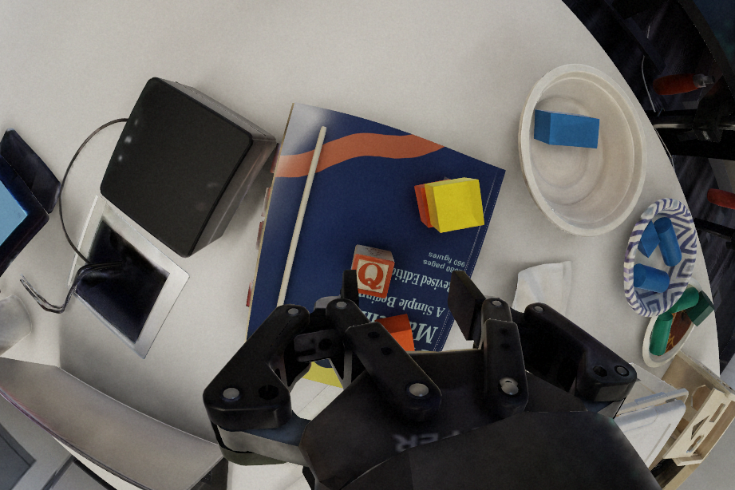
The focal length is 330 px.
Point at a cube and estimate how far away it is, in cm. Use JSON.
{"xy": [369, 280], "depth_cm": 24.1}
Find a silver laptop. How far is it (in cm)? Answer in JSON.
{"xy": [45, 399], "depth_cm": 24.3}
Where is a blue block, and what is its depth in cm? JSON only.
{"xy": [554, 121], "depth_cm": 22.8}
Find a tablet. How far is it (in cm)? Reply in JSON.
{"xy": [8, 214], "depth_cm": 23.2}
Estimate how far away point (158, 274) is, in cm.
33.2
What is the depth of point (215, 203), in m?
0.238
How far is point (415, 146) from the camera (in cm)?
24.1
